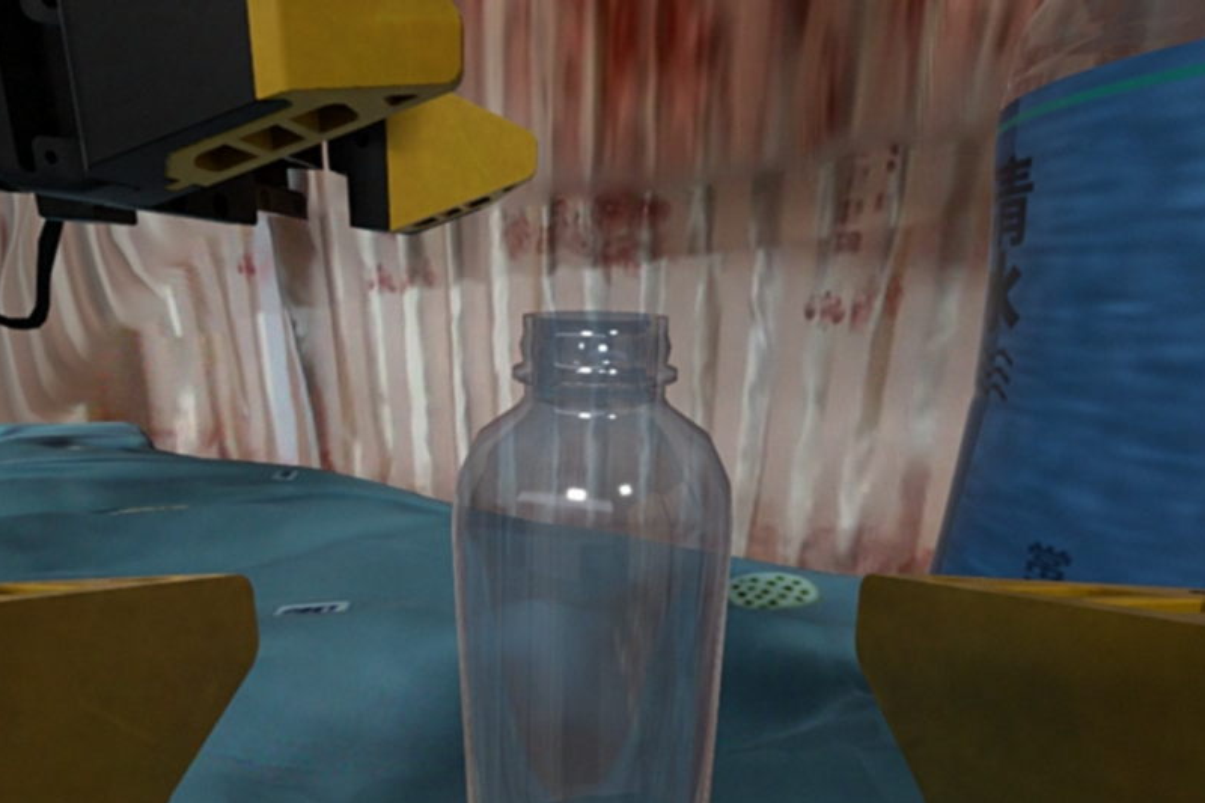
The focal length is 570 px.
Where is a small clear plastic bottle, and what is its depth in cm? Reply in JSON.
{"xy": [585, 520], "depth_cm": 8.1}
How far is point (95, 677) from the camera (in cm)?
6.2
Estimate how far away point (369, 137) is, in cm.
21.2
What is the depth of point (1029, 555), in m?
0.138
